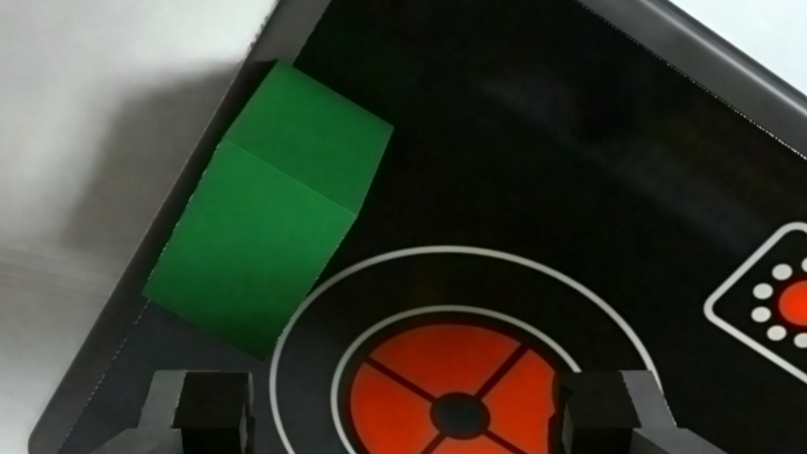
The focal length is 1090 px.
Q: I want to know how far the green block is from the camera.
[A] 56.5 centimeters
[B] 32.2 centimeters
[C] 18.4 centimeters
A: [C] 18.4 centimeters
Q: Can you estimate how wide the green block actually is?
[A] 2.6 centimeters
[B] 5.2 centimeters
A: [A] 2.6 centimeters
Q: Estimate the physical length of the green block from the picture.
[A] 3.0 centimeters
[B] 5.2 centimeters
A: [B] 5.2 centimeters
